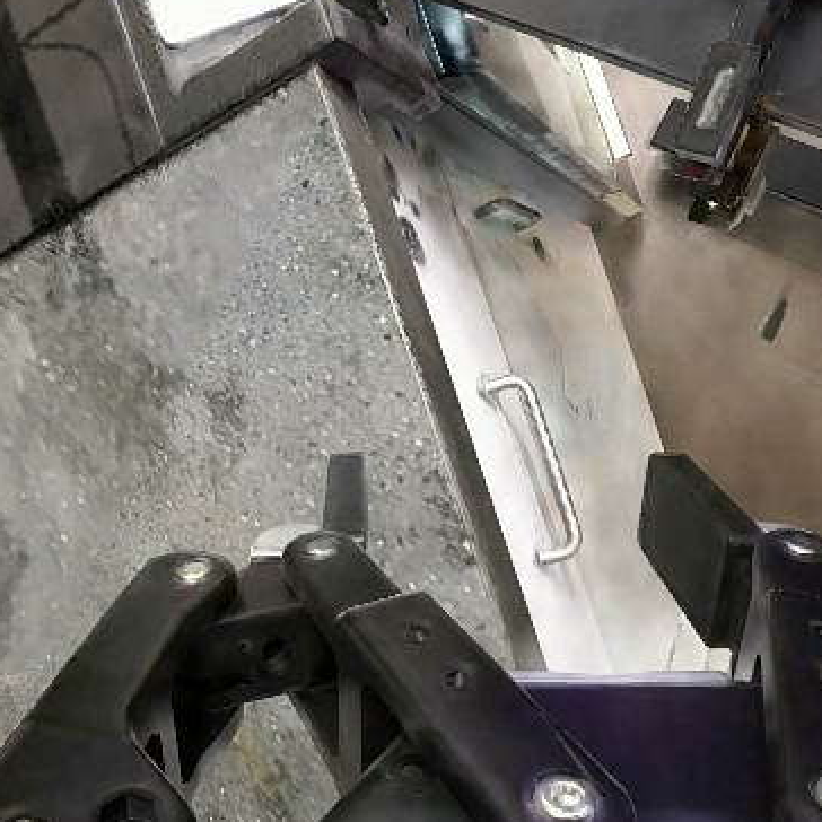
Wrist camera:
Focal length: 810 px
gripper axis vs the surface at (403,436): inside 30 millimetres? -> No
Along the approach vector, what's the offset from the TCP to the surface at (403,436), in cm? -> 17.0 centimetres in the pointing direction.
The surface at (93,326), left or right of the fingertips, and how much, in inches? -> Approximately 6.5 inches to the left.
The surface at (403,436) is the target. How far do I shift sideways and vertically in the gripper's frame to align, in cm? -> Go 0.8 centimetres to the left and 5.8 centimetres down.
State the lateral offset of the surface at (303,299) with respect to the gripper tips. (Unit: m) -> 0.051 metres to the left.
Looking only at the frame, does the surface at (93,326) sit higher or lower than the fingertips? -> The surface at (93,326) is higher in the frame.
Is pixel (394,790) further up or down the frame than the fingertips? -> In the frame, pixel (394,790) appears further down.
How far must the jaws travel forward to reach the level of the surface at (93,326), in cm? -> I'd say 26.0 centimetres.
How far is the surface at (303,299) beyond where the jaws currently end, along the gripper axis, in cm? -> Something like 20.6 centimetres.
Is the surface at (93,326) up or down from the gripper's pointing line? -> Move the gripper down.
